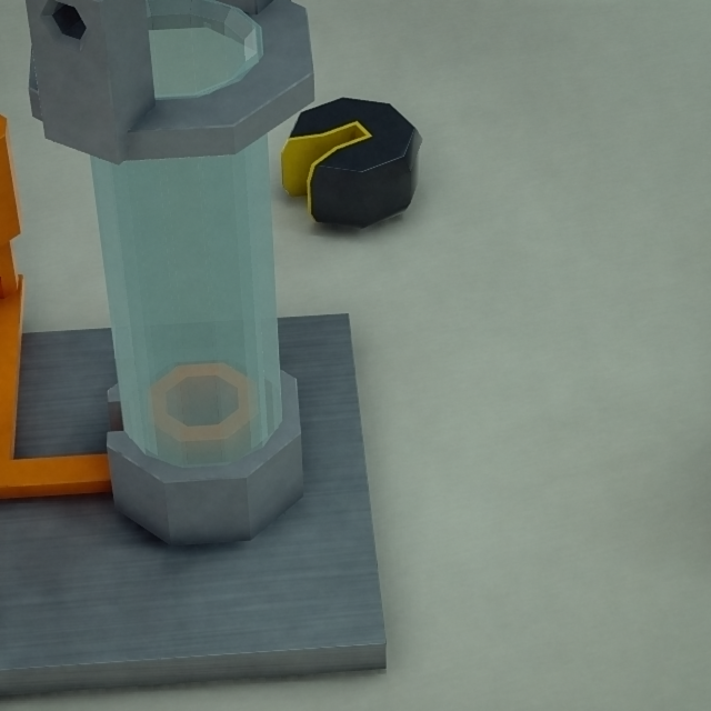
Ranking the spot at (68,166) and the spot at (418,419) by distance from the camera, which comes out farther?
Options: the spot at (418,419) | the spot at (68,166)
the spot at (68,166)
Ranking the spot at (443,542) and the spot at (74,226) by distance from the camera, which comes out farther?
Options: the spot at (74,226) | the spot at (443,542)
the spot at (74,226)
Ranking the spot at (31,60) and the spot at (323,279) by distance from the camera, which comes out farther?
Options: the spot at (31,60) | the spot at (323,279)
the spot at (323,279)
Next, the distance between the spot at (323,279) and the spot at (68,166).
Options: 15.6 centimetres | 8.2 centimetres | 29.6 centimetres
8.2 centimetres
